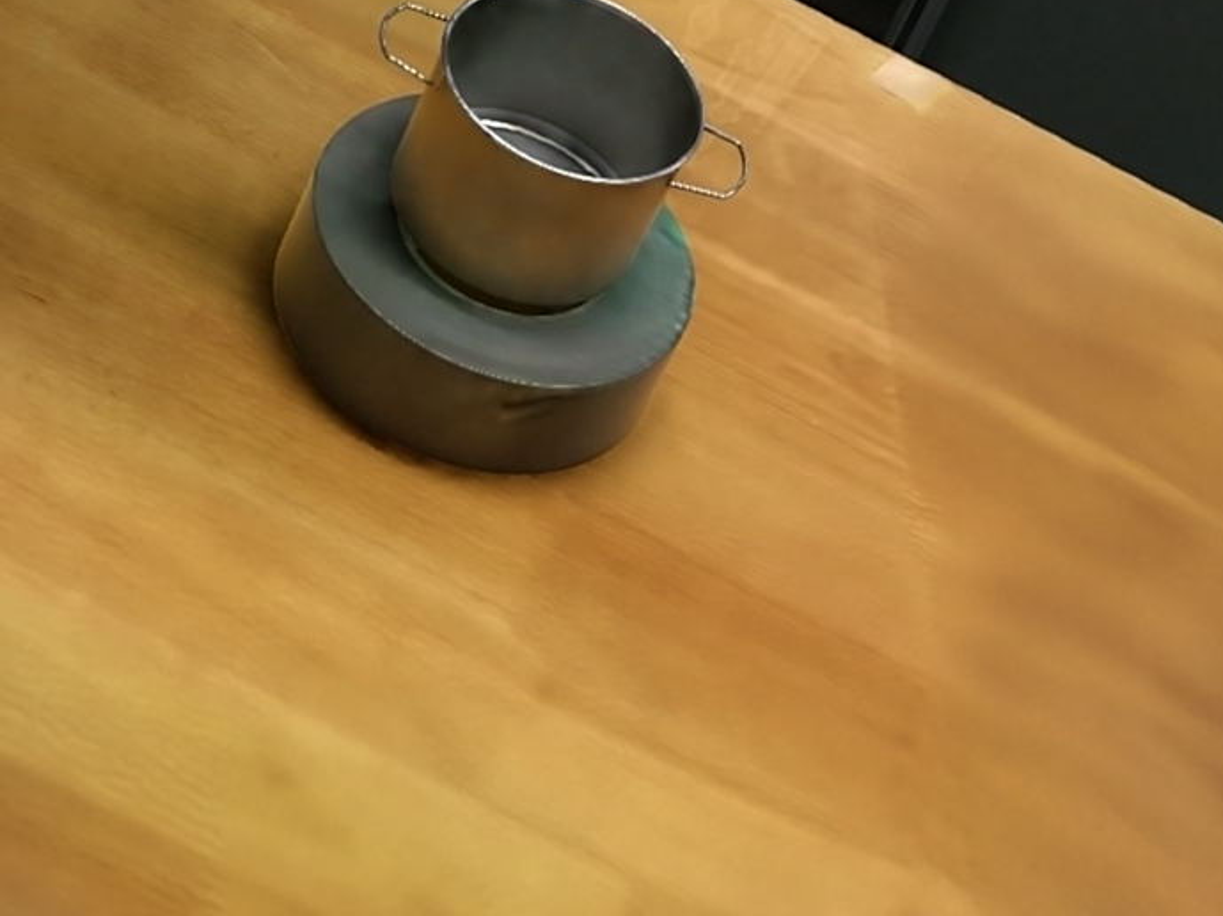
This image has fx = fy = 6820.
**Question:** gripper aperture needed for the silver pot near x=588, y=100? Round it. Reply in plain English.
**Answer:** Measured across, the silver pot near x=588, y=100 comes to 11 cm.

